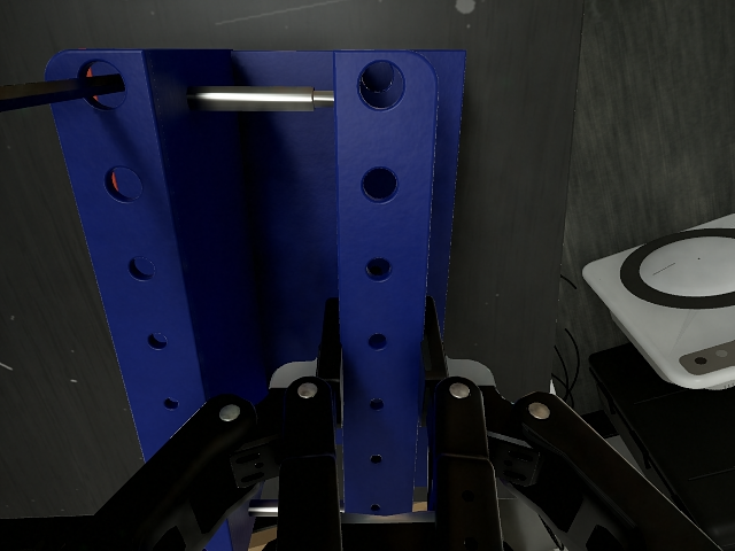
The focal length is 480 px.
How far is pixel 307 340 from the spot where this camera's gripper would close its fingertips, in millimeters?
71

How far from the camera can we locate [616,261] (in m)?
1.205

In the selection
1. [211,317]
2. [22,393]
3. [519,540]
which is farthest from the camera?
[519,540]

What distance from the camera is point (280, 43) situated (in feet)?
0.637

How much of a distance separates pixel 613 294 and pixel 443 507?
45.34 inches

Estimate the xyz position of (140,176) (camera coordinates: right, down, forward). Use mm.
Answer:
(-55, -24, 117)

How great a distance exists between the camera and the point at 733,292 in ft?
3.161

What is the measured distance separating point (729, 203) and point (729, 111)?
8.86 inches

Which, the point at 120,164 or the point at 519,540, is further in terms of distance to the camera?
the point at 519,540

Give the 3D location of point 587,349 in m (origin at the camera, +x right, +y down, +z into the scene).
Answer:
(0.627, 0.211, 1.368)

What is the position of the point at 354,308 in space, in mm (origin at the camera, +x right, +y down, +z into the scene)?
(-4, 9, 133)

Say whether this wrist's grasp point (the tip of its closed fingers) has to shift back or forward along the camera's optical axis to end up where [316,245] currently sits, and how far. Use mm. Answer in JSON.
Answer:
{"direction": "forward", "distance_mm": 41}

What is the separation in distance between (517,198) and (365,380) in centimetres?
12.1

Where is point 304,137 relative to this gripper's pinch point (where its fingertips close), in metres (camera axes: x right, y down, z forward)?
(-0.028, -0.068, 0.022)

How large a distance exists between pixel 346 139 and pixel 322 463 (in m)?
0.072

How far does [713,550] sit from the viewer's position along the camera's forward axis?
0.089 m

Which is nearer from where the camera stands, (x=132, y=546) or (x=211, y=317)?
(x=132, y=546)

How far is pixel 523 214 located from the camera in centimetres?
22.1

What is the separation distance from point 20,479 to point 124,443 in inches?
3.14

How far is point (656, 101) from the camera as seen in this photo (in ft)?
3.567

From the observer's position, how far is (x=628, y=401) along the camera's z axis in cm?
116.6

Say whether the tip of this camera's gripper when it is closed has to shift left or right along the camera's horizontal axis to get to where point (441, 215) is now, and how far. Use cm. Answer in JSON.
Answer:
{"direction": "right", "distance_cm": 2.2}

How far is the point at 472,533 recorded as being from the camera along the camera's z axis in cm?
8.7

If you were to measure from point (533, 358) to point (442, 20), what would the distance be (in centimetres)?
16.9

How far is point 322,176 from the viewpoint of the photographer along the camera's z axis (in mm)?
192

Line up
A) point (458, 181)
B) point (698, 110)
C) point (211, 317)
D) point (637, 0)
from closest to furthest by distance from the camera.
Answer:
point (211, 317) < point (458, 181) < point (637, 0) < point (698, 110)

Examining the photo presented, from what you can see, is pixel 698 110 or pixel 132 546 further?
pixel 698 110
